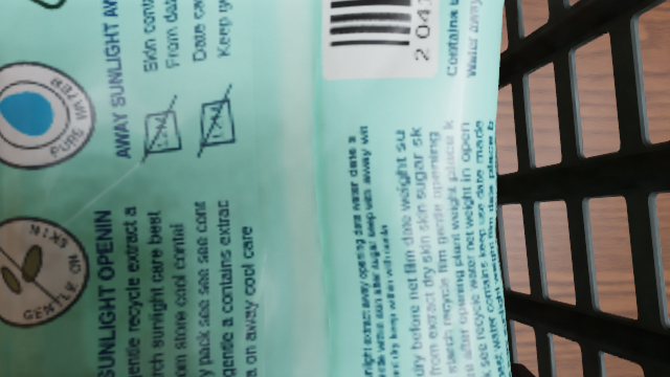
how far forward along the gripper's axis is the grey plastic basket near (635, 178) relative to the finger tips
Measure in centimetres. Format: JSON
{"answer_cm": 3.2}
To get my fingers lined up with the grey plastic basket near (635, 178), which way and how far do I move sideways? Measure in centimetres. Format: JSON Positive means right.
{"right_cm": 6.8}
